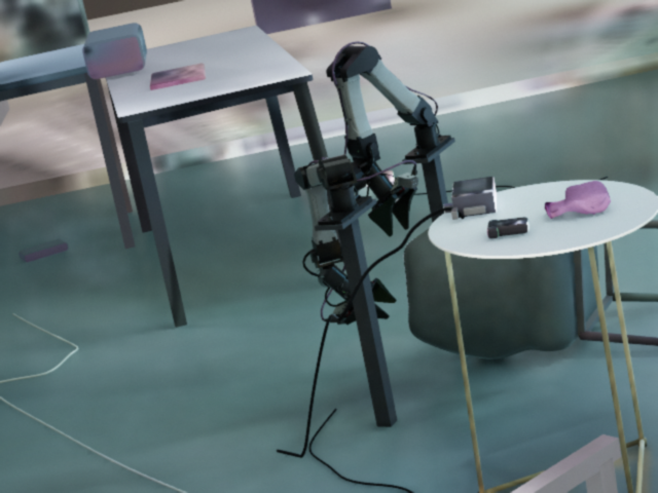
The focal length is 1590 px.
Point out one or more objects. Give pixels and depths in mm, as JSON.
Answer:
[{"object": "white round side table", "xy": [609, 227], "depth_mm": 3343}, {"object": "black gadget", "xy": [499, 229], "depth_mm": 3402}]

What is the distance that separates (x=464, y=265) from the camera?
4.410 metres

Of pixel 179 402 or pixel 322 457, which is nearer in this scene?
pixel 322 457

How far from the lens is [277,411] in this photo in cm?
451.1

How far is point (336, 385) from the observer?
181.54 inches

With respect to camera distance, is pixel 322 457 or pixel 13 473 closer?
pixel 322 457

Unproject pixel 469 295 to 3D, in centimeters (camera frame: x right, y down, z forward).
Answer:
(38.9, 13.5, 441.7)

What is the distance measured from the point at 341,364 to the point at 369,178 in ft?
2.245

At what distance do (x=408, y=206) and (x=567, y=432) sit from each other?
0.837 metres

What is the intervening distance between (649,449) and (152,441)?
1421mm

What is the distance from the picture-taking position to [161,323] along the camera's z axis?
17.934ft

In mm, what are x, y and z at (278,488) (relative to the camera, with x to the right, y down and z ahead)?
(-129, 612, 4023)

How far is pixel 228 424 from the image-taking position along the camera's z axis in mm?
4485

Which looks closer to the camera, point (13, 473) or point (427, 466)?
point (427, 466)

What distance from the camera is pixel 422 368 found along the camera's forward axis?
15.138 ft

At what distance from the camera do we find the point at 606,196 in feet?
11.304

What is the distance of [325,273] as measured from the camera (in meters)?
4.470

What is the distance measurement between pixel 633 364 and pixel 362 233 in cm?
186.4
